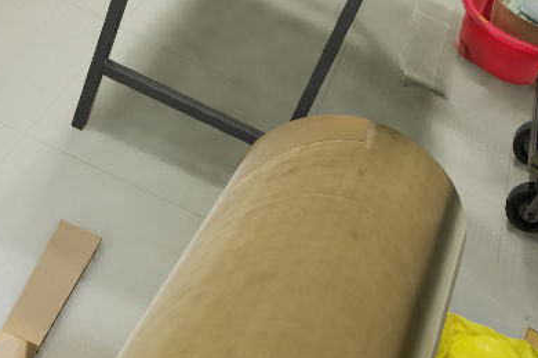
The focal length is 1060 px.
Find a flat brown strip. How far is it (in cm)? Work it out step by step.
Position in the image: (71, 266)
Edges: (8, 317), (46, 336)
Apparent size = √((46 - 8)² + (336 - 317)²) = 42 px
Actual size ≈ 8.1 cm
Distance from the camera = focal length × actual size / apparent size = 1060 × 8.1 / 42 = 204.4 cm
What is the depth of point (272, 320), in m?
1.595
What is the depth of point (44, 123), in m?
2.525
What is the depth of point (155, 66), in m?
2.881
